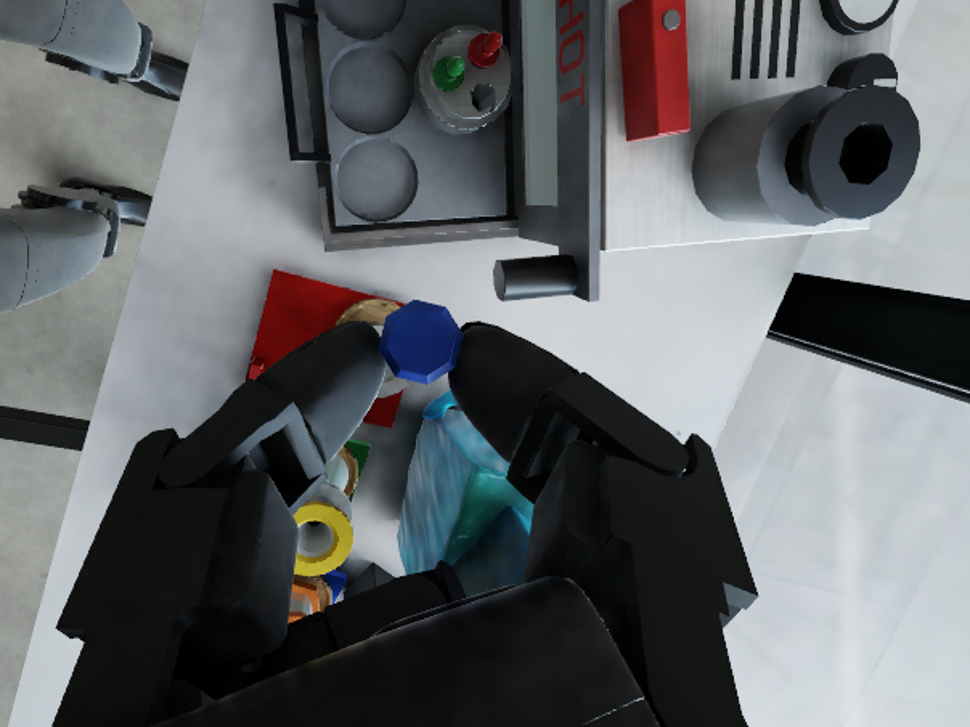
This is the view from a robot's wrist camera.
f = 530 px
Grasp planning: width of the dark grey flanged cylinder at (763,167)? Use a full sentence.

The breadth of the dark grey flanged cylinder at (763,167) is about 0.046m.

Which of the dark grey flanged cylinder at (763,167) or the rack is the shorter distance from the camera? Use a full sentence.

The dark grey flanged cylinder at (763,167) and the rack differ in depth, and the closer of them is the dark grey flanged cylinder.

